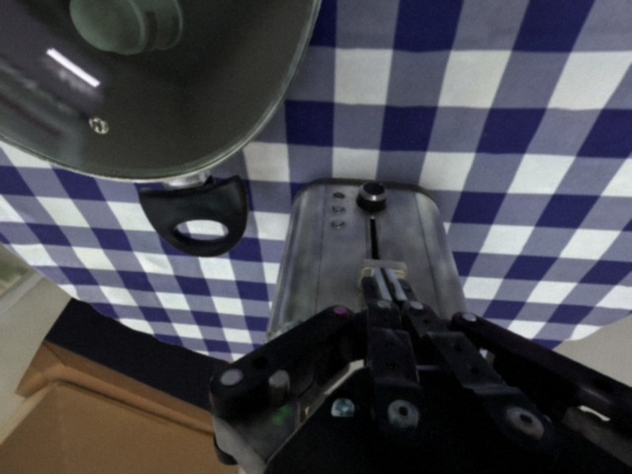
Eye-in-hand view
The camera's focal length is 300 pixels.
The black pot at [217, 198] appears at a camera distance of 20.7 centimeters.
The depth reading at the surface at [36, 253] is 41.8 centimeters.
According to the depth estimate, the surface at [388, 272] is 15.5 centimeters from the camera.
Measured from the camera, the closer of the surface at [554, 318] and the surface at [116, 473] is the surface at [554, 318].
